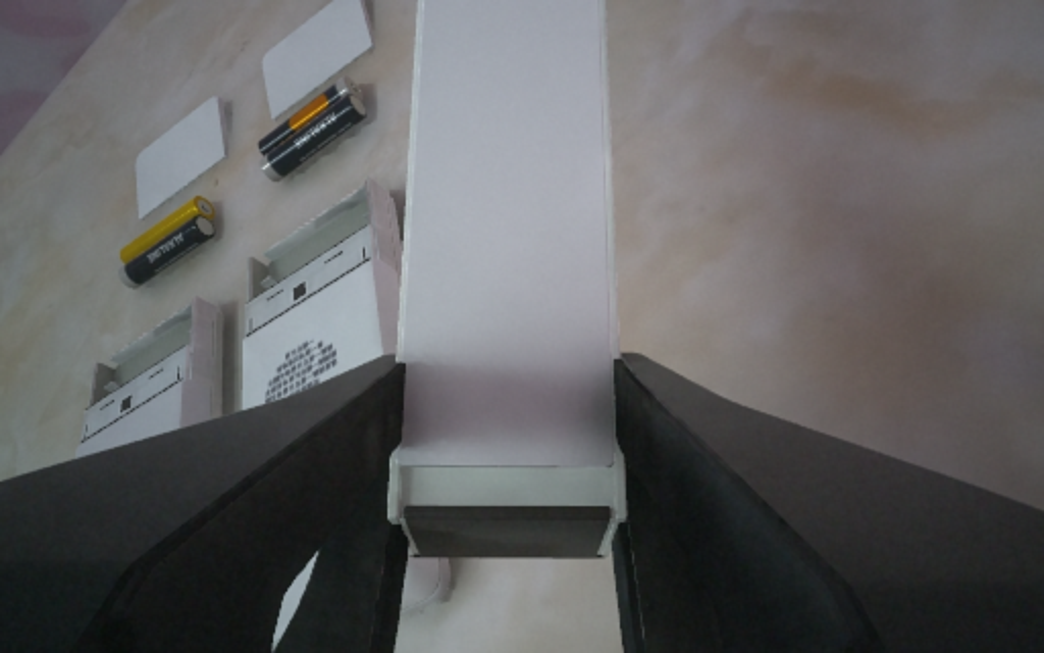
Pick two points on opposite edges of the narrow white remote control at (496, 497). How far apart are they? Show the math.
Real size ~ 2.8 cm
Edge pixels: (387, 514), (625, 478)
Size in the image = sqrt((625 - 387)**2 + (514 - 478)**2) = 241 px
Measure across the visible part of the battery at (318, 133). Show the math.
Real size ~ 4.4 cm
Edge pixels: (265, 173), (360, 103)
Size in the image = sqrt((360 - 265)**2 + (173 - 103)**2) = 118 px
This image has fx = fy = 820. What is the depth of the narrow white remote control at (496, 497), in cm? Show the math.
Depth = focal length * real size / size in the image = 820 * 2.8 / 241 = 9.5 cm
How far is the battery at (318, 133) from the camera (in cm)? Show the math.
Depth = focal length * real size / size in the image = 820 * 4.4 / 118 = 30.6 cm
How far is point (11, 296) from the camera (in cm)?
39.3
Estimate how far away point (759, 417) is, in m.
0.070
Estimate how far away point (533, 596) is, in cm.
17.7
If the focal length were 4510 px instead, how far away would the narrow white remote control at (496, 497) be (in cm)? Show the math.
Depth = focal length * real size / size in the image = 4510 * 2.8 / 241 = 52.4 cm
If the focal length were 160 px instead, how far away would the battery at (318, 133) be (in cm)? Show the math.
Depth = focal length * real size / size in the image = 160 * 4.4 / 118 = 6.0 cm
